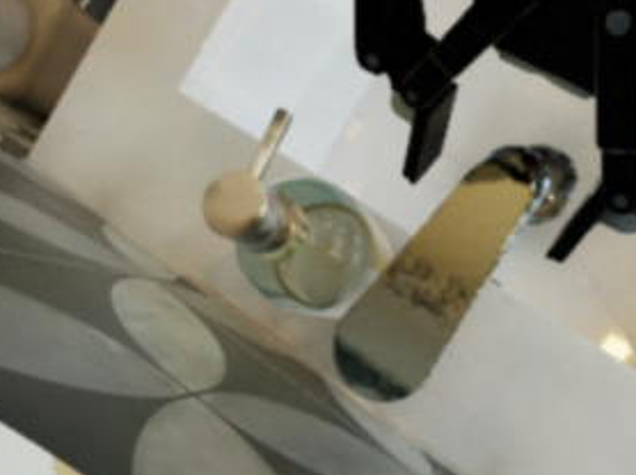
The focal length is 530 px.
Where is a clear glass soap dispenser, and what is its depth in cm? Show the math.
Position in the image: (335, 259)
Edges: (240, 265), (340, 188)
Size in the image = √((340 − 240)² + (265 − 188)²) = 126 px
Real size ≈ 6.5 cm
Distance from the camera = focal length × real size / size in the image = 530 × 6.5 / 126 = 27.3 cm
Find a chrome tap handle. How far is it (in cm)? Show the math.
Position in the image: (465, 240)
Edges: (350, 390), (534, 178)
Size in the image = √((534 − 350)² + (390 − 178)²) = 281 px
Real size ≈ 11.6 cm
Distance from the camera = focal length × real size / size in the image = 530 × 11.6 / 281 = 21.9 cm
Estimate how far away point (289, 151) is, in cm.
50.6
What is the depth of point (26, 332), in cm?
18.3
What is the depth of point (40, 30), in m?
0.71
